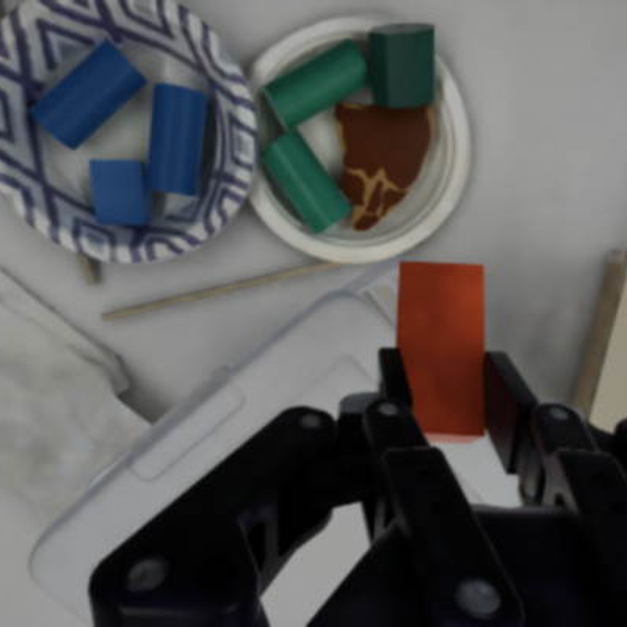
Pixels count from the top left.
The estimated distance from the small blue block seen at (124, 199) to the green cylinder seen at (309, 79) is 5 in.
Comparing the wooden skewer seen at (281, 275) and the blue cylinder seen at (65, 110), the more distant object is the wooden skewer.
